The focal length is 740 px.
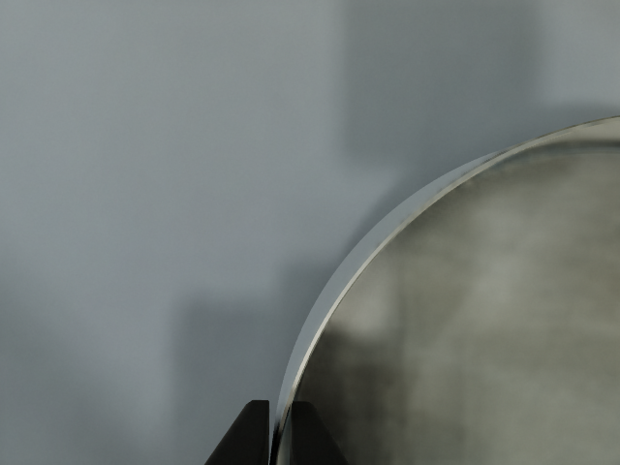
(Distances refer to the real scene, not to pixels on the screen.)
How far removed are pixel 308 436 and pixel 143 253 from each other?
93 millimetres

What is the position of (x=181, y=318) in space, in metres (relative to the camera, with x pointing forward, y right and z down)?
(0.177, -0.031, 0.021)

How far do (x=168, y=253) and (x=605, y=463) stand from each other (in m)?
0.104

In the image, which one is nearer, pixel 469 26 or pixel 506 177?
pixel 506 177

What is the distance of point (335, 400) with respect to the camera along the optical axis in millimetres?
128

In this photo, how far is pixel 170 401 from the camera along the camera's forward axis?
0.177 meters

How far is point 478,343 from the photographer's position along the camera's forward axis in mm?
128

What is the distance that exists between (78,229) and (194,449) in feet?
0.196

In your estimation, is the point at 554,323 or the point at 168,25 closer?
the point at 554,323

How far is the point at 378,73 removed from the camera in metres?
0.177

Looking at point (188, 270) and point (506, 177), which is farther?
point (188, 270)

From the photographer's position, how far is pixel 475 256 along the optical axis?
128 millimetres

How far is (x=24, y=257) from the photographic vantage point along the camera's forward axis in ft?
0.575

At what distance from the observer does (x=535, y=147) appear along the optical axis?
12.6 cm

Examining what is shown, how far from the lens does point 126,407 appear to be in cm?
17.7

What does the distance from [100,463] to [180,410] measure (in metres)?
0.023

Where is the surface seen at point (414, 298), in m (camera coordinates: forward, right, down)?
(0.127, 0.018, 0.011)

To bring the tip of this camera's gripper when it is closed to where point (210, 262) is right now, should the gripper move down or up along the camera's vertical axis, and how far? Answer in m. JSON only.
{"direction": "up", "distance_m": 0.024}

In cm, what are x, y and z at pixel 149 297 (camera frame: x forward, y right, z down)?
(17.6, -3.8, 1.6)

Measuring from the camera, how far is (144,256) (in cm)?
17.6

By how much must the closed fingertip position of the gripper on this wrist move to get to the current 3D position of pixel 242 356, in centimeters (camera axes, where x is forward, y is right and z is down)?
(6.4, -1.2, -0.1)

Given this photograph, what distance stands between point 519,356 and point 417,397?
0.019m

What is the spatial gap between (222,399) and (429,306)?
71 millimetres

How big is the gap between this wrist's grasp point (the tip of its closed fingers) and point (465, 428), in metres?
0.035

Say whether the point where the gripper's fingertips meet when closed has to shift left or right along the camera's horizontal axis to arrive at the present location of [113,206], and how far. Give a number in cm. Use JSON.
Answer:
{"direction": "left", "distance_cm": 4.2}
